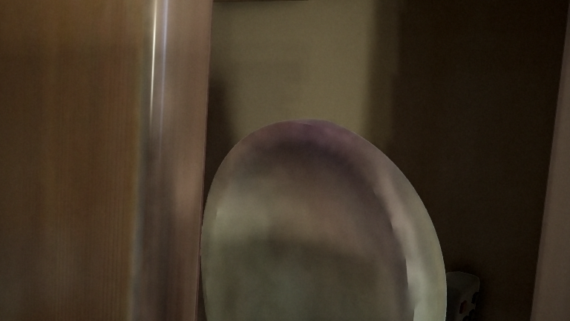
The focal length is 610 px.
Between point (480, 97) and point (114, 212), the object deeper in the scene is point (480, 97).
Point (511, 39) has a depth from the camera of 13.2 in.
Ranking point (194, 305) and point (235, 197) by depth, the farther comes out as point (194, 305).
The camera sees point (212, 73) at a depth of 17.9 in.
